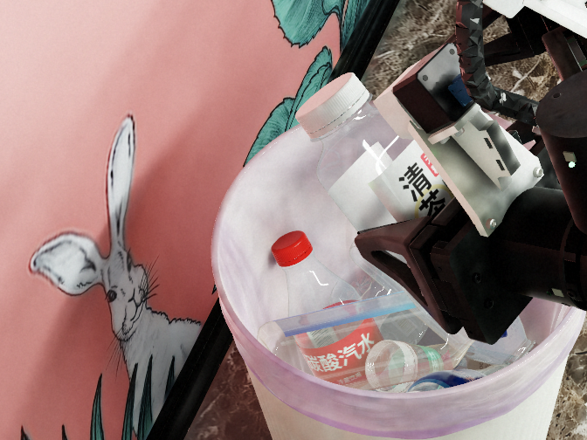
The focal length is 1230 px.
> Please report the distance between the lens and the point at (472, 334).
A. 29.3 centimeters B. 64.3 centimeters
B
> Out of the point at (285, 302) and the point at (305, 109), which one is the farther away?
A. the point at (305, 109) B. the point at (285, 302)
B
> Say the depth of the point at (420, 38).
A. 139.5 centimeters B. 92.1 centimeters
A
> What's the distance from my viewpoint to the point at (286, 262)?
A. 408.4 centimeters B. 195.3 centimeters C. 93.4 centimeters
C
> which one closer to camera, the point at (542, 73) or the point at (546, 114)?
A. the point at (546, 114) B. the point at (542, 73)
A
